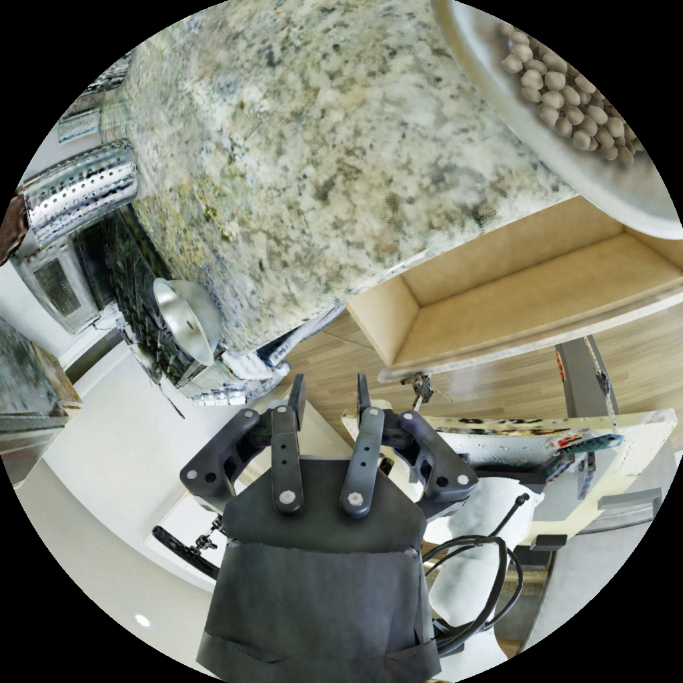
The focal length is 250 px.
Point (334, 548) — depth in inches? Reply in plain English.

2.6 in from the camera.

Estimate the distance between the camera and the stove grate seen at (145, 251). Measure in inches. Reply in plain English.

11.7 in, roughly.

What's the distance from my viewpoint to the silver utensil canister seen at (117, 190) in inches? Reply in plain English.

Around 8.0 in.

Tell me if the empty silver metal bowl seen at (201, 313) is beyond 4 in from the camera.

yes

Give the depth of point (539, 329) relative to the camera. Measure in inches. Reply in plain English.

The depth is 11.5 in.

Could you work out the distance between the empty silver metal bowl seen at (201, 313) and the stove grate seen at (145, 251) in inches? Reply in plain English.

About 7.9 in apart.

